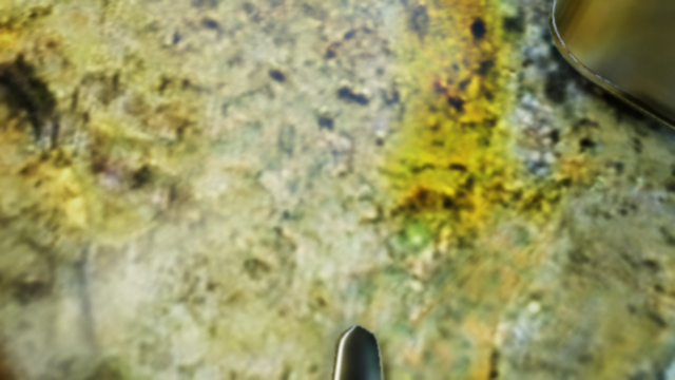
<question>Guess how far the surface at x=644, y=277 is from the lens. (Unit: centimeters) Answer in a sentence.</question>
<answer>Looking through the camera, the surface at x=644, y=277 is about 20.1 centimeters away.</answer>
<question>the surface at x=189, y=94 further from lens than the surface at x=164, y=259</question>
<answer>Yep</answer>
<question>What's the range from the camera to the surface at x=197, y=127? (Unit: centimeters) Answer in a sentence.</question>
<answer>The camera depth at the surface at x=197, y=127 is 23.6 centimeters.</answer>
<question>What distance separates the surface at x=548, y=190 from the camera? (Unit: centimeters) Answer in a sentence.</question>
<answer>From the viewpoint of this photo, the surface at x=548, y=190 is 21.8 centimeters away.</answer>
